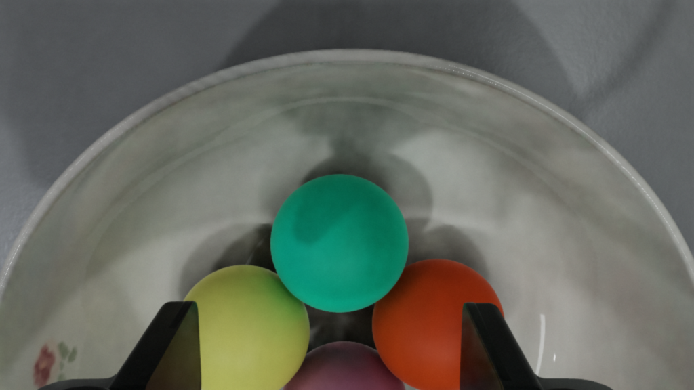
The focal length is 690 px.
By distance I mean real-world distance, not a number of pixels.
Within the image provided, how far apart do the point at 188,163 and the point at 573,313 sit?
4.85 inches

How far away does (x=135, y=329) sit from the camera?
0.212 meters

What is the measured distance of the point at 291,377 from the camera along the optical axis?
20.0 cm

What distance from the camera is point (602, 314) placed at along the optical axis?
7.90 inches

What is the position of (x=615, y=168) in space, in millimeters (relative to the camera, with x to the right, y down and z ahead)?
(59, -6, 152)

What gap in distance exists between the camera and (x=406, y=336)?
19.1 cm

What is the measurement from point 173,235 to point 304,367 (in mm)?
56

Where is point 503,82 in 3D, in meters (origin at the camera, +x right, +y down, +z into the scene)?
(0.033, -0.024, 0.146)

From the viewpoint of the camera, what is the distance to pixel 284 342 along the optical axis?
19.1cm

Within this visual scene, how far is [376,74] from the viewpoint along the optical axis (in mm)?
159

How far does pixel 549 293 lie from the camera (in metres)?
0.213

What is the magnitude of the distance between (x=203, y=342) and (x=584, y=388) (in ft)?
0.363

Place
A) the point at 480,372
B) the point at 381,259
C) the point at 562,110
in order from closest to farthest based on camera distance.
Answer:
the point at 480,372, the point at 562,110, the point at 381,259

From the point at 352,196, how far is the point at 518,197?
52 millimetres

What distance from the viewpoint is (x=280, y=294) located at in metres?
0.196

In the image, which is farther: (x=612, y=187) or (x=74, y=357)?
(x=74, y=357)

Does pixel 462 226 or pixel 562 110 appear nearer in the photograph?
pixel 562 110
